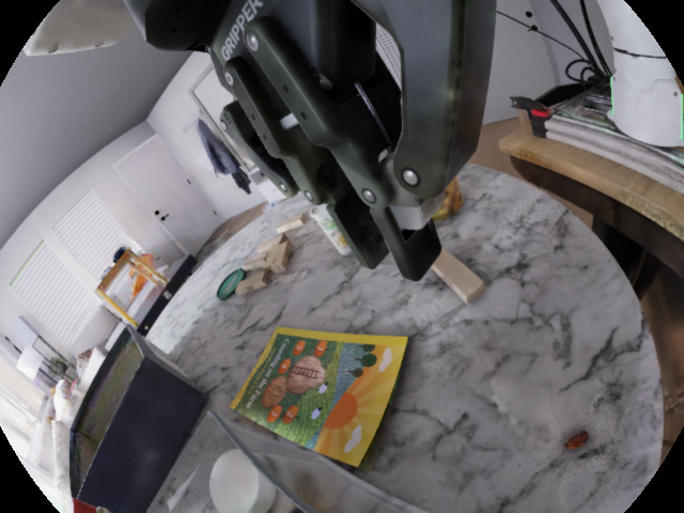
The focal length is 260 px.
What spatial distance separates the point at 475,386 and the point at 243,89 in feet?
0.79

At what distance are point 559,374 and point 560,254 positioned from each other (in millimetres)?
128

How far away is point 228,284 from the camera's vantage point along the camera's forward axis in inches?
21.39

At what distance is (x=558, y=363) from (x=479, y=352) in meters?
0.07

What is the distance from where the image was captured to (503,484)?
10.8cm

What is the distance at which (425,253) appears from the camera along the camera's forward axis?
10.0cm

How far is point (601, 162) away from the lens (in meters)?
0.27

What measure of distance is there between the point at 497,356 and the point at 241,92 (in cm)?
24.4

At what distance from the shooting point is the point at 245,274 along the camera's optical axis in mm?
533

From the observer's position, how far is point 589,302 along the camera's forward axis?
0.519 ft

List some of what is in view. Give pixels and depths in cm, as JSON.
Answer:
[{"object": "wooden block", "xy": [455, 277], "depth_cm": 24.9}, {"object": "clear plastic organizer", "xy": [205, 442], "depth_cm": 12.1}, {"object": "yellow book", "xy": [296, 397], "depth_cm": 24.2}]

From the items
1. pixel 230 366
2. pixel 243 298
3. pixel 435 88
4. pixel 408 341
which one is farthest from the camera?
pixel 243 298

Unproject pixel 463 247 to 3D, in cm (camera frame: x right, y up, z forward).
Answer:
(14.5, 1.1, 29.1)

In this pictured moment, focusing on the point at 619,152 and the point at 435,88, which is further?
the point at 619,152

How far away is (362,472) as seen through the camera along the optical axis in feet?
0.54

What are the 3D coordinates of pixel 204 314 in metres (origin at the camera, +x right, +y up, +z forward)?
(-0.301, -0.128, 0.513)

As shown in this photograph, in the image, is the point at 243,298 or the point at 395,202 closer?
the point at 395,202

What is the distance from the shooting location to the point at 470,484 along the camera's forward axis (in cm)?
12.1
